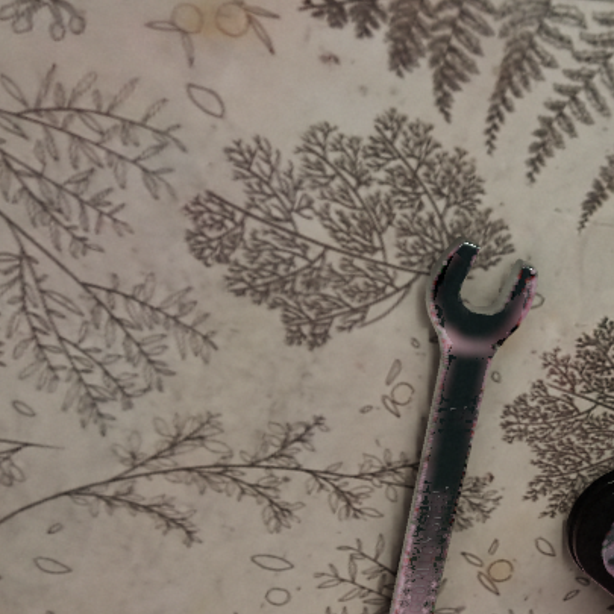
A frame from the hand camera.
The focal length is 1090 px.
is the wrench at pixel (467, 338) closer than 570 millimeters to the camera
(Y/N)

Y

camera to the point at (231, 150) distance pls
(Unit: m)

around 0.247 meters

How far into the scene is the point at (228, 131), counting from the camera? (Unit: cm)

around 24.5 centimeters

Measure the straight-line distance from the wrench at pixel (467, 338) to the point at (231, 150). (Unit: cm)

around 7.2 centimeters

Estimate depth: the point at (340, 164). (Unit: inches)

around 9.9 inches

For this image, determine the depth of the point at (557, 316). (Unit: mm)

around 272 millimeters

